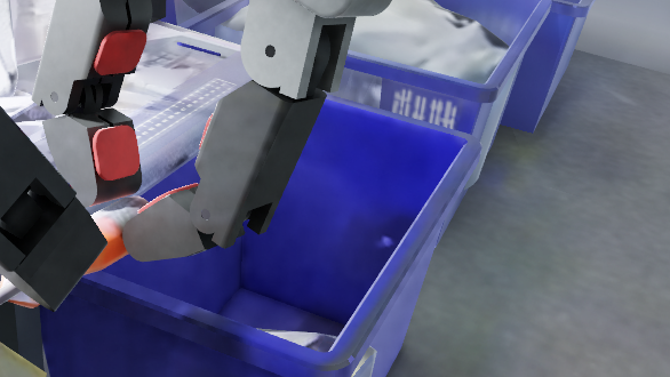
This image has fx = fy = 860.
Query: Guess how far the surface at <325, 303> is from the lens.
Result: 5.6 ft
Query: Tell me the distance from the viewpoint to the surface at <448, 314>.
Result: 5.9 ft
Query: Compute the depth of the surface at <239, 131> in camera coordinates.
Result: 1.4 ft
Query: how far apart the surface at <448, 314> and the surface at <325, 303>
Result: 0.9 ft
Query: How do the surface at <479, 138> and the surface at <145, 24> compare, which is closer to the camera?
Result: the surface at <145, 24>
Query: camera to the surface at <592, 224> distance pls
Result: 7.2 ft
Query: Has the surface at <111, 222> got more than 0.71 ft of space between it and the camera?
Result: yes
